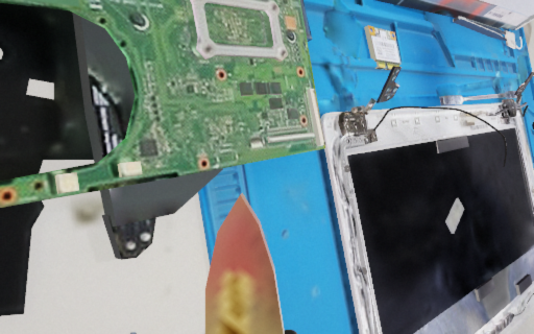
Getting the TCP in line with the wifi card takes 8.9 cm right and 6.1 cm up.
